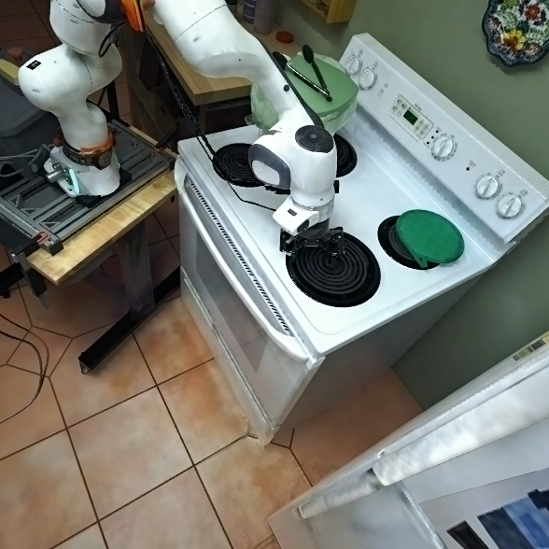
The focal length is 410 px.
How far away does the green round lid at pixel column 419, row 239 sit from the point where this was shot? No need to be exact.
About 112 cm from the camera.

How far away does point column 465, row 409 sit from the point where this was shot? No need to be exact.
About 41 cm from the camera.

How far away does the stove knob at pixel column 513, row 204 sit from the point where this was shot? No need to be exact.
About 98 cm from the camera.

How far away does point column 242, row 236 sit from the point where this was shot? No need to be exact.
About 104 cm from the camera.

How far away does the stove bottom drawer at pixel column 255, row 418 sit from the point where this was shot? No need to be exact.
About 152 cm from the camera.

